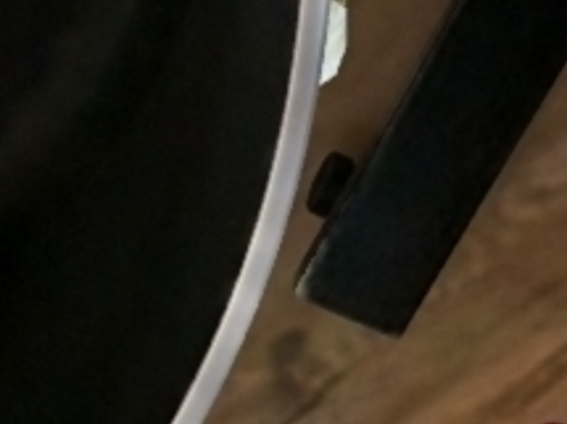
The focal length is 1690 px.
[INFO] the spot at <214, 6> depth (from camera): 18.4 cm
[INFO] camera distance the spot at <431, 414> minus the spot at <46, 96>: 109.3 cm
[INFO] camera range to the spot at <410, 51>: 118.8 cm
